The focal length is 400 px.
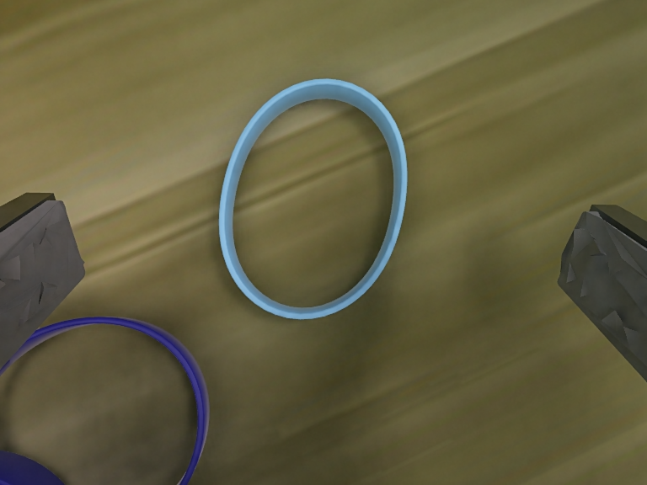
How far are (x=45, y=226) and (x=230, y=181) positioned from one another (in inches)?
2.40

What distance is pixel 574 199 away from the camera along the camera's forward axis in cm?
13.2

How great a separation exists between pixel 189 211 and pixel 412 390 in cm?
9.2

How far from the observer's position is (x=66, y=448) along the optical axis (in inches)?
4.97

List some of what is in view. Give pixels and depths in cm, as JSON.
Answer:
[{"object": "light blue wristband", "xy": [383, 122], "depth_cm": 12.3}, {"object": "dark blue wristband", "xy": [181, 352], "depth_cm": 11.7}]

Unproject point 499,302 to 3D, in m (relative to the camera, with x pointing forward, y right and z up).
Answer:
(0.131, 0.058, -0.020)

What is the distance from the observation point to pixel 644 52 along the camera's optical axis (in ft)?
0.439

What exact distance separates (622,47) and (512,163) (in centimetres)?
5.4

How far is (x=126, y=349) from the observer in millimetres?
127

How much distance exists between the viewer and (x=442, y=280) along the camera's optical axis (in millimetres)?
130

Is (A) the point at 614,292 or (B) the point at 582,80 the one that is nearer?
(A) the point at 614,292

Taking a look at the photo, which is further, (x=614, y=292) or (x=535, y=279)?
(x=535, y=279)

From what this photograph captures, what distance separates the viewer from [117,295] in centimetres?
12.8

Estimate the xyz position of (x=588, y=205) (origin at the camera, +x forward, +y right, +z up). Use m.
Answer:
(0.132, 0.088, 0.012)

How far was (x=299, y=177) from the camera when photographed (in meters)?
0.130

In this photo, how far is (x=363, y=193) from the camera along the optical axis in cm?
13.0

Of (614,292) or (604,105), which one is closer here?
(614,292)
